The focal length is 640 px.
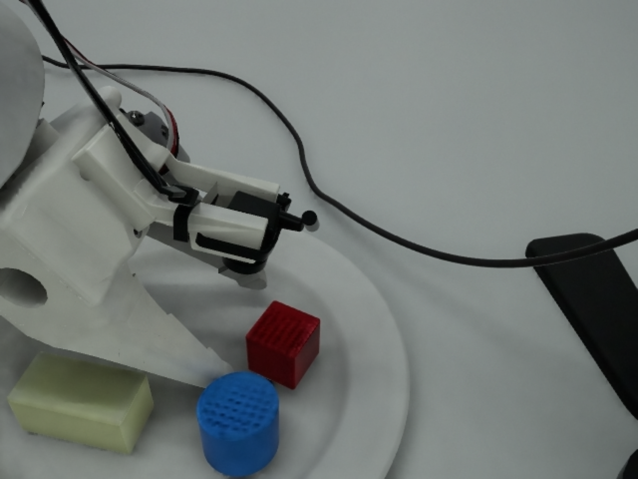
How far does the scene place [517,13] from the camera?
501 mm

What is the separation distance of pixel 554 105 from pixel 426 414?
0.806 feet

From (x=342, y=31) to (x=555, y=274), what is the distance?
0.271 m

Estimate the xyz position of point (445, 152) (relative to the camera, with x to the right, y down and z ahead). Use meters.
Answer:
(0.070, -0.048, 0.355)

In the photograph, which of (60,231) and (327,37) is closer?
(60,231)

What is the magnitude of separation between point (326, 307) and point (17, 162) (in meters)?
0.133

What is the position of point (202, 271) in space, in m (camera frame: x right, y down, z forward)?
(-0.051, 0.014, 0.280)

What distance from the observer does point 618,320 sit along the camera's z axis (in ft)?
0.834

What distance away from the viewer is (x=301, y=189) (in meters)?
0.327

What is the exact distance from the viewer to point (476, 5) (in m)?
0.512

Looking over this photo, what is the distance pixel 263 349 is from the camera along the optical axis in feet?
0.738

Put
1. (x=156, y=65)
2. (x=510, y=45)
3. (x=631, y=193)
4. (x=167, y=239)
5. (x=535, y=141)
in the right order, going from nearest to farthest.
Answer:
(x=167, y=239), (x=631, y=193), (x=535, y=141), (x=156, y=65), (x=510, y=45)

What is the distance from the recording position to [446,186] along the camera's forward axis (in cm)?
33.1

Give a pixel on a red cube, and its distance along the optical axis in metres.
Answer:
(281, 324), 0.230 metres

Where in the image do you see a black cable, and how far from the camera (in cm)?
(491, 263), 22.7 cm

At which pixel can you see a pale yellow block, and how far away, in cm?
[113,394], 20.8 cm

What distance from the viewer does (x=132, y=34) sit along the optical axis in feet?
1.503

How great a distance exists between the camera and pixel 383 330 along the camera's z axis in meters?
0.241

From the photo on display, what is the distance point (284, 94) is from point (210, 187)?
0.225 meters

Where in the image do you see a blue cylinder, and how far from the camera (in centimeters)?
(230, 436), 19.4 centimeters

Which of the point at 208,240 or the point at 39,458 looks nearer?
the point at 208,240
